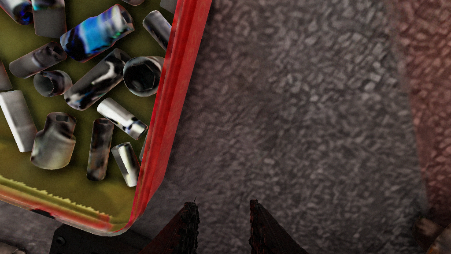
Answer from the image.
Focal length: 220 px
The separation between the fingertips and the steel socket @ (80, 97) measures 13.8 centimetres.
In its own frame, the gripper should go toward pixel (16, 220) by 22.8 centimetres to the left and 11.6 centimetres down.
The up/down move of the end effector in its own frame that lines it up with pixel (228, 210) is 7.9 centimetres down.
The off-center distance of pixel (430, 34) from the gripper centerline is 13.5 centimetres to the right.
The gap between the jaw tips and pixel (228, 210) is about 11.6 centimetres.
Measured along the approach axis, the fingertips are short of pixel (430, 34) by 8.0 centimetres.
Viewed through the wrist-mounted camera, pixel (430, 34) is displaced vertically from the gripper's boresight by 7.3 centimetres up.
